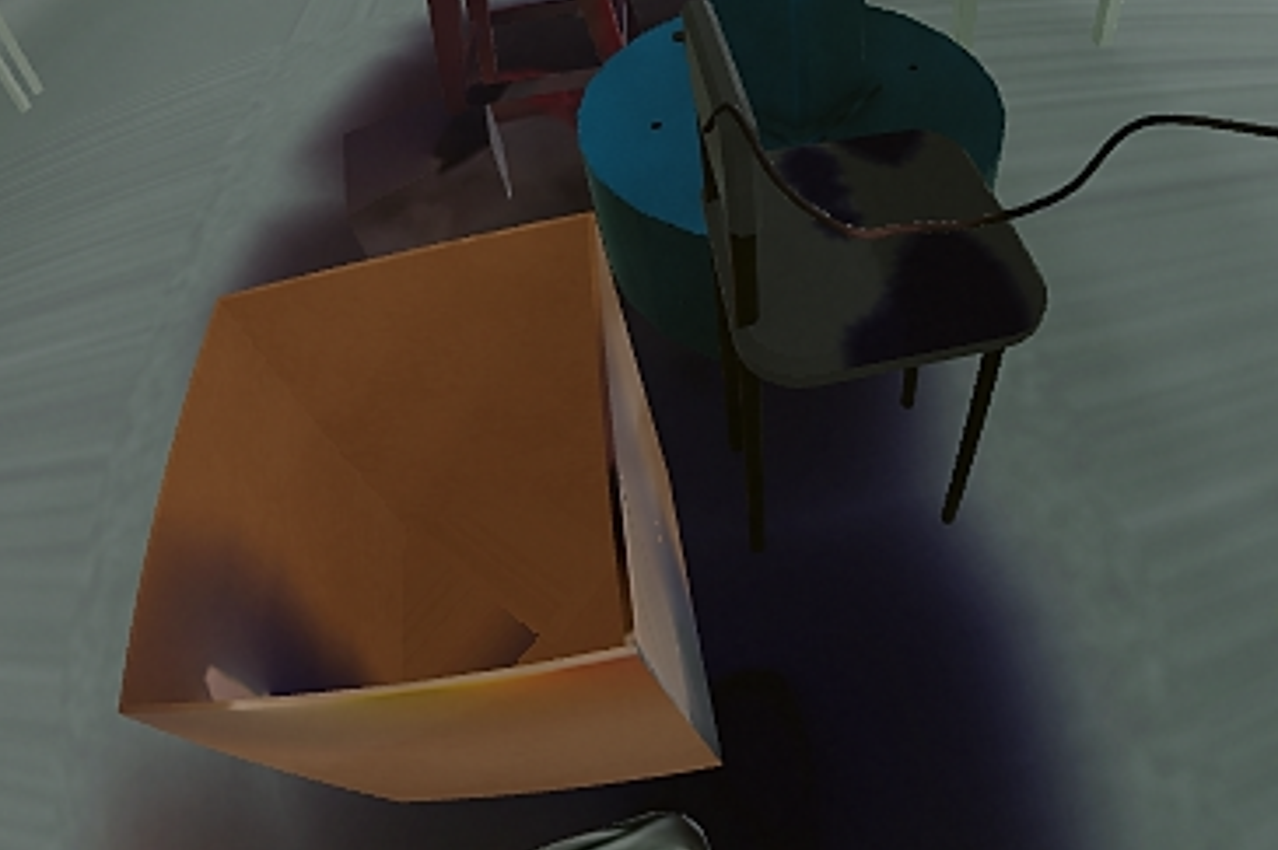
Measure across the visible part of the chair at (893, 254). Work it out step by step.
True size ≈ 24.9 cm
Opposite edges: (714, 276), (1021, 240)
Size in pixels = √((1021 - 714)² + (276 - 240)²) = 309 px
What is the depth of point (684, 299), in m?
0.948
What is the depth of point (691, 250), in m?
0.866
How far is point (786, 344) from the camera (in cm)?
55.4
